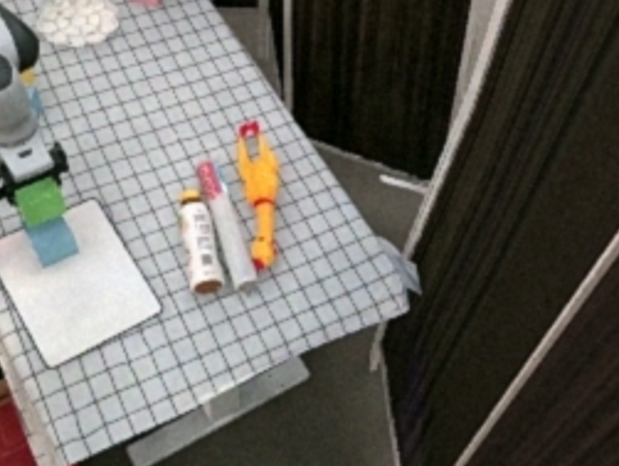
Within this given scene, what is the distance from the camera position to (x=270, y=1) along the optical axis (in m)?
2.678

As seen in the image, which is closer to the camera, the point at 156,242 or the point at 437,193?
the point at 437,193

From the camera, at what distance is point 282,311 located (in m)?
1.666

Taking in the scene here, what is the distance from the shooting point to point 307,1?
2001 millimetres

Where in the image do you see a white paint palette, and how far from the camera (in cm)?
(65, 28), 199.7 cm

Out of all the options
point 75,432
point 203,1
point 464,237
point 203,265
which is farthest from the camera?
point 203,1

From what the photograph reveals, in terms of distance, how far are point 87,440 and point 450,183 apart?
0.776 m

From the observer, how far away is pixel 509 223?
1178 millimetres

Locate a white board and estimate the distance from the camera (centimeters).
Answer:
(102, 279), 168.0 centimeters

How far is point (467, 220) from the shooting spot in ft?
4.630

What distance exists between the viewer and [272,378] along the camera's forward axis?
2.334 m

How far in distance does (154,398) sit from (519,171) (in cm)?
80.5

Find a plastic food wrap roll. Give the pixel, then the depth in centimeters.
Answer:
[245,277], 164.7 centimeters

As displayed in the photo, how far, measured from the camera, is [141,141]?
1.853 meters

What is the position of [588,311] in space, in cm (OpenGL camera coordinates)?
(28.1, -8.0, -82.5)

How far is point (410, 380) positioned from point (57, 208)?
32.09 inches

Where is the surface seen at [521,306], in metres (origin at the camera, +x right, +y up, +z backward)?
(0.288, -0.101, -1.123)

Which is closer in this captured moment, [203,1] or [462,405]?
[462,405]

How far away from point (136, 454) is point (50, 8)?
1.107m

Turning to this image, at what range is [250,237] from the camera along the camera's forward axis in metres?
1.748
